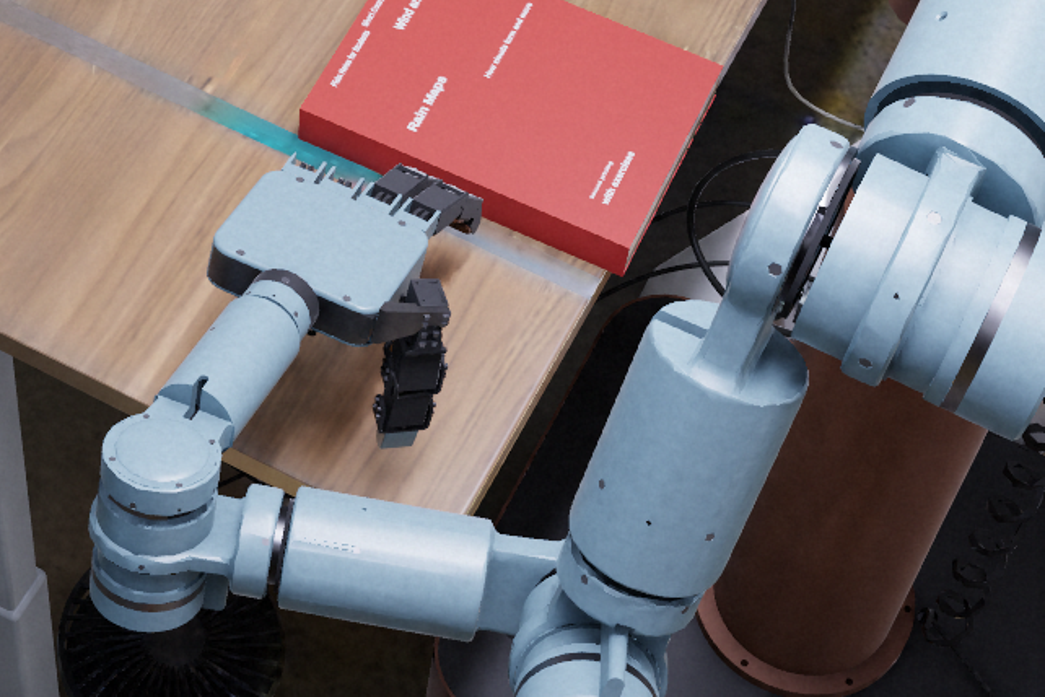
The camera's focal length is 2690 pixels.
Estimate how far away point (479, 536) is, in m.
1.413
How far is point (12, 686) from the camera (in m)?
2.232
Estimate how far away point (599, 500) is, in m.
1.303
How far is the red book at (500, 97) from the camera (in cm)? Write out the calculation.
Actual size: about 24.0 cm
Opposite edges: (347, 32), (675, 172)
Apparent size = sqrt((675 - 347)^2 + (172 - 32)^2) = 357 px
Distance from the camera = focal length * actual size / apparent size = 2690 * 24.0 / 357 = 180.8 cm
